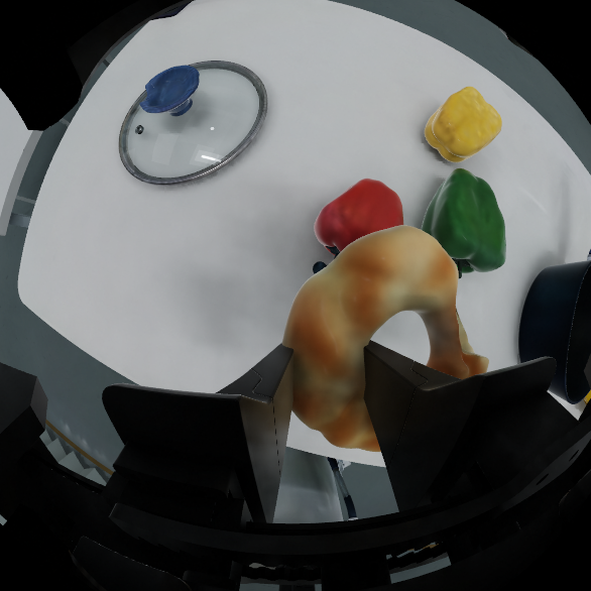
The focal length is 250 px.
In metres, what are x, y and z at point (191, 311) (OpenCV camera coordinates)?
(-0.095, 0.014, 0.217)

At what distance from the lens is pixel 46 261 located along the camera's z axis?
0.210m

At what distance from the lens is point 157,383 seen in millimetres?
220

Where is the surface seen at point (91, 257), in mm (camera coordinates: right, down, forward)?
(-224, -42, 211)

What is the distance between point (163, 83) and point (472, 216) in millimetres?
292

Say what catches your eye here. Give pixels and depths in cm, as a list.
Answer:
- clear glass lid [201, 97]: 18.1 cm
- donut [326, 341]: 8.8 cm
- yellow bell pepper [453, 122]: 16.0 cm

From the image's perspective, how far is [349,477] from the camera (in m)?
1.024

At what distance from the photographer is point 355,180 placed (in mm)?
213

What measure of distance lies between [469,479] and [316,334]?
0.067 m

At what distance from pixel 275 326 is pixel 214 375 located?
7.6cm

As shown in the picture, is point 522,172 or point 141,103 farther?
point 522,172

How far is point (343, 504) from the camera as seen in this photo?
1.036 m

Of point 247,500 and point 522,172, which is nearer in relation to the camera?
point 247,500

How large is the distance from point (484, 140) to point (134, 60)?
1.497 feet

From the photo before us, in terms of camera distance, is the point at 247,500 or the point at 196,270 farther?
the point at 196,270

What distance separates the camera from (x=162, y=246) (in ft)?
0.699

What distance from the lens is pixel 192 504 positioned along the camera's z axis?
0.031 meters

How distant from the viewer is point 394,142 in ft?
0.692
